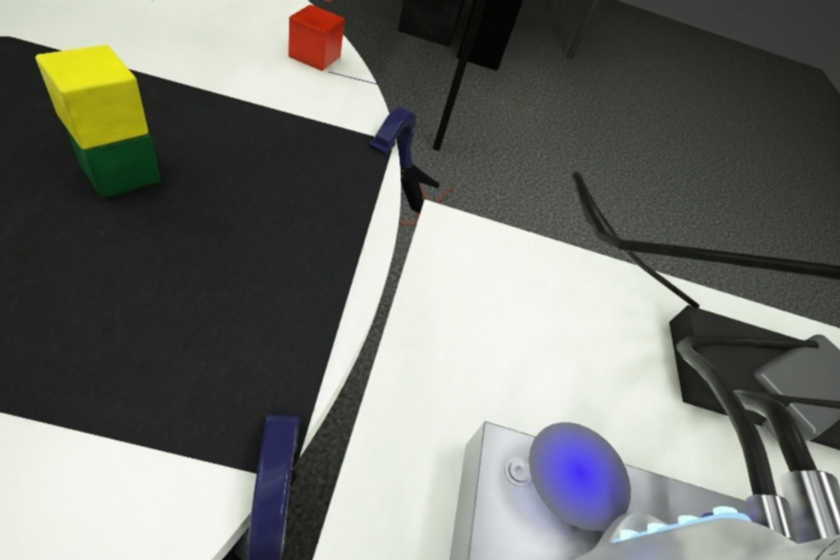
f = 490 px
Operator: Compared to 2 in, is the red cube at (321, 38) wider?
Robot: yes
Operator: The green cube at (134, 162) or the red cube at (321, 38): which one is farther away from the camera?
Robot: red cube
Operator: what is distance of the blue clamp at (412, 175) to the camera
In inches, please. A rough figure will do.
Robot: 24
